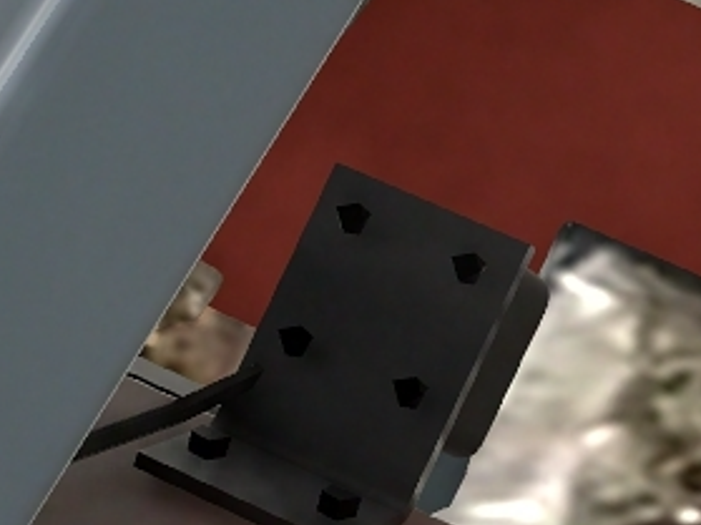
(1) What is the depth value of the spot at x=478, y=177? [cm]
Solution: 69.8cm.
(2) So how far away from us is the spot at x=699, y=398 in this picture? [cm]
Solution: 64.2cm.
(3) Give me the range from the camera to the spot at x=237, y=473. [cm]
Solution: 54.0cm.
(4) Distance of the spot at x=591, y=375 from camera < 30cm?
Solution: Nope.
